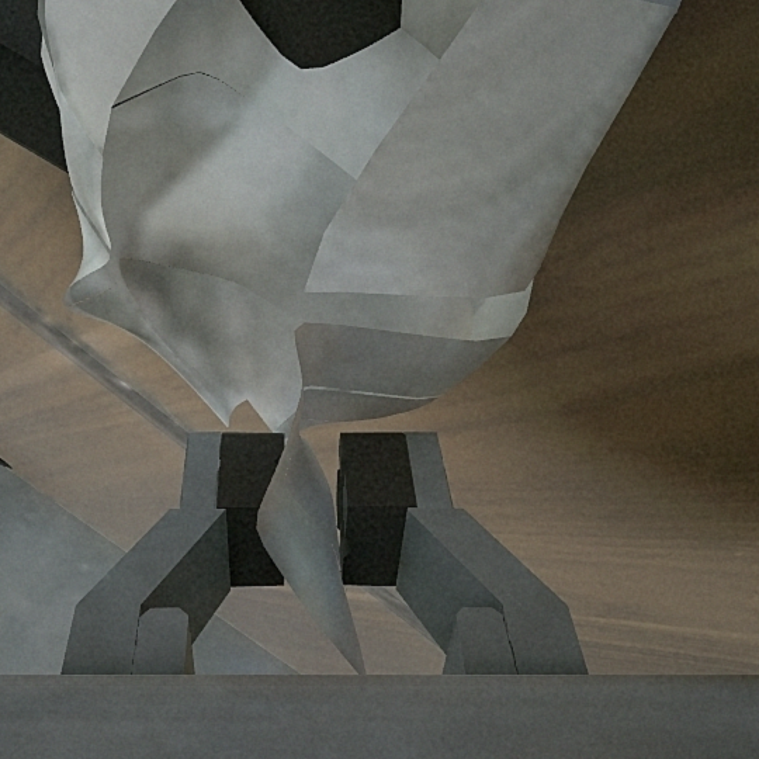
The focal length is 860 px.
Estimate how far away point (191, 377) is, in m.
0.169
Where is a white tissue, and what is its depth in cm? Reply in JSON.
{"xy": [468, 113], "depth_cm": 8.6}
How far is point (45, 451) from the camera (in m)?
0.439
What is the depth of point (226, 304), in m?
0.164
